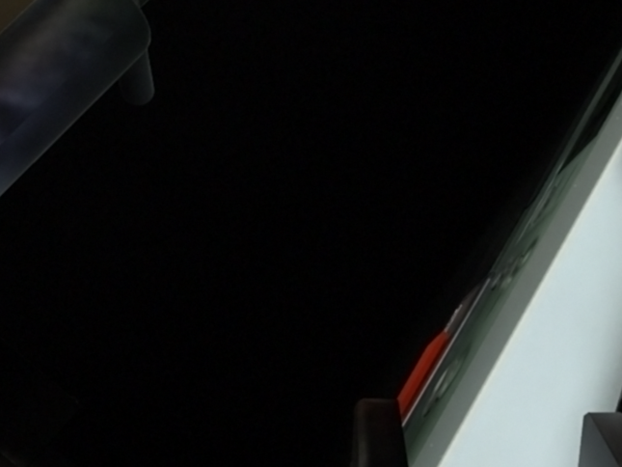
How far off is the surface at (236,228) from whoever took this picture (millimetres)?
Roughly 1105 mm.
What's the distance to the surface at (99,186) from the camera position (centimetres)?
Roughly 110.4 cm.
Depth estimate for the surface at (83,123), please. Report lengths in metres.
Roughly 1.124 m.
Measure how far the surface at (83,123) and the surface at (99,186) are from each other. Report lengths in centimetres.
Roughly 7.6 cm.
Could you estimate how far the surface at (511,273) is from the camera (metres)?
Roughly 0.318 m.
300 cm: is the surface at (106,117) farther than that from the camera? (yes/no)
No.
